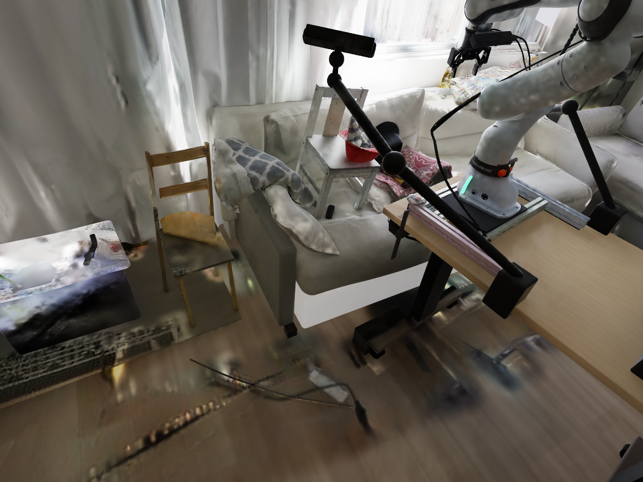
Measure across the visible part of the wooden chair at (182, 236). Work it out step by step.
Actual size ≈ 30.6 cm
Edge pixels: (156, 240), (220, 231)
Size in the image = √((220 - 156)² + (240 - 231)²) = 65 px
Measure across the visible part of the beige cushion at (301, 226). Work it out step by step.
Actual size ≈ 36.9 cm
Edge pixels: (265, 190), (329, 254)
Size in the image = √((329 - 265)² + (254 - 190)²) = 91 px
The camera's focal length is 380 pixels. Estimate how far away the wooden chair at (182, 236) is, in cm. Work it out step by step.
Depth = focal length × actual size / size in the image = 380 × 30.6 / 65 = 178.9 cm
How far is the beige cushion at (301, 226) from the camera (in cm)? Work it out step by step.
Depth = focal length × actual size / size in the image = 380 × 36.9 / 91 = 154.1 cm
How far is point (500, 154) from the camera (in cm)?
119.1
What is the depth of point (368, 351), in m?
1.783
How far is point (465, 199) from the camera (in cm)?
129.5
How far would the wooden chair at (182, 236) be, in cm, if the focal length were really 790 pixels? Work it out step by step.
Depth = focal length × actual size / size in the image = 790 × 30.6 / 65 = 371.9 cm
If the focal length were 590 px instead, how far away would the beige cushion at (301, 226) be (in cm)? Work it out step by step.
Depth = focal length × actual size / size in the image = 590 × 36.9 / 91 = 239.2 cm
